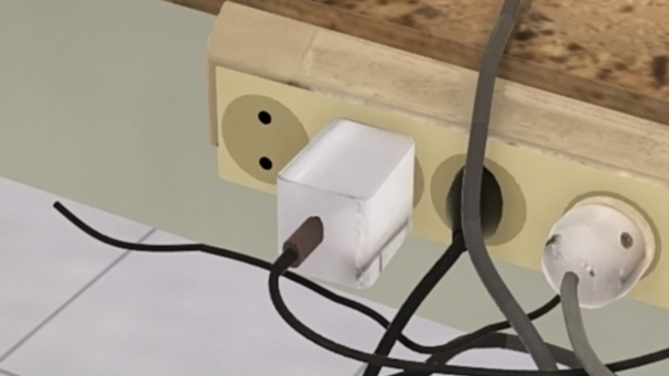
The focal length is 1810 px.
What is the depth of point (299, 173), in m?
0.591
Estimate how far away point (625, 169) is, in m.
0.591
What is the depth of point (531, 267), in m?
0.626
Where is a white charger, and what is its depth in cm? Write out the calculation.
Pixel: (368, 179)
Endpoints: (323, 279), (365, 123)
Apparent span = √((365 − 323)² + (279 − 123)²) = 162 px
Actual span ≈ 5.6 cm
Depth = focal length × actual span ÷ apparent span = 1810 × 5.6 ÷ 162 = 62.6 cm
